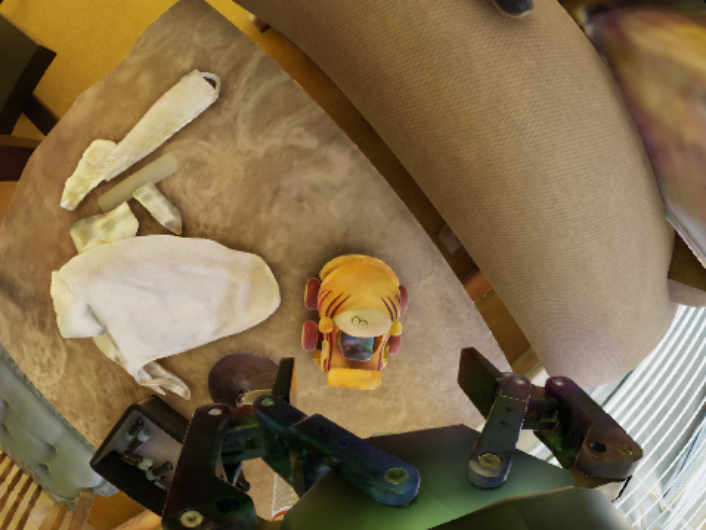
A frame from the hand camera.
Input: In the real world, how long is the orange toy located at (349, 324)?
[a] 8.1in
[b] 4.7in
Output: [b] 4.7in
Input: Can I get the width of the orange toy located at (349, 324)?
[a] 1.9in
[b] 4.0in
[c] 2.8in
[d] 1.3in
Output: [c] 2.8in
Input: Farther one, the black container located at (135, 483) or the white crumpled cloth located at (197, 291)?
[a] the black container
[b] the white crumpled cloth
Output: [a] the black container
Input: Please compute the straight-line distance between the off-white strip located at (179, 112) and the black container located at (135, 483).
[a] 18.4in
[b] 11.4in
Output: [a] 18.4in
